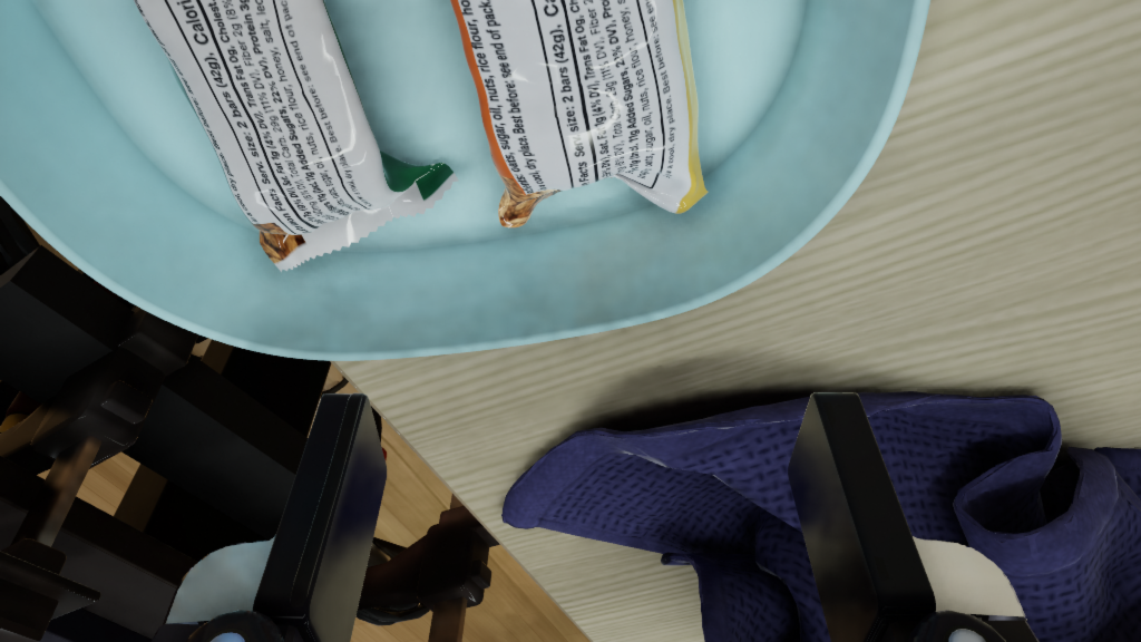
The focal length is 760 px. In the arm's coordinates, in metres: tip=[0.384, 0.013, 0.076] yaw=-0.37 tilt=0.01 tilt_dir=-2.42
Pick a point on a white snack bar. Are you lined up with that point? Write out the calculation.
White snack bar: pixel (239, 88)
Spot straight below the gripper: (582, 185)
Error right in the image: about -0.063 m
Error up in the image: about 0.039 m
Image right, in the arm's axes = (cos(yaw), sin(yaw)) = (cos(-0.37), sin(-0.37)) = (0.932, -0.362)
Image up, in the arm's axes = (-sin(yaw), cos(yaw)) = (0.362, 0.932)
Move = error right * image right + error up * image up = -0.063 * (0.932, -0.362) + 0.039 * (0.362, 0.932) = (-0.045, 0.059) m
New position = tip + move = (0.384, 0.013) + (-0.045, 0.059) = (0.339, 0.072) m
Length of the move = sqrt((-0.045)^2 + 0.059^2) = 0.074 m
Lined up (within 0.02 m)? 0.074 >= 0.02, so no
